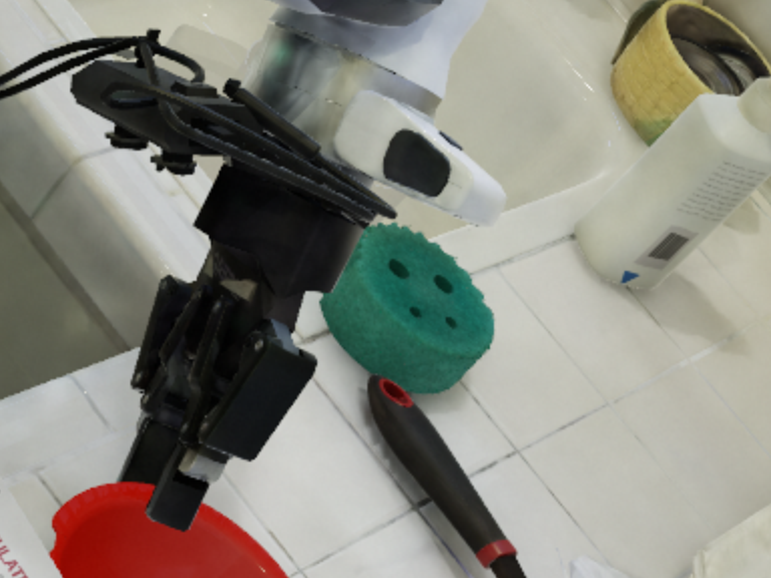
Tell me the width of the white soap bottle at (x=697, y=191) in the real world. (in feet) Reply in plain English. Answer: Roughly 0.2 ft.
What's the physical length of the white soap bottle at (x=697, y=191)? (in feet) Reply in plain English. Answer: Maybe 0.5 ft.
I want to know how far the yellow green container at (x=651, y=105) is from the camera. (in feet) Reply in plain English. Answer: The camera is 5.7 ft from the yellow green container at (x=651, y=105).
How far from the camera would you say the white soap bottle at (x=697, y=191) is? (in feet) Reply in plain English. Answer: Looks like 5.1 ft.
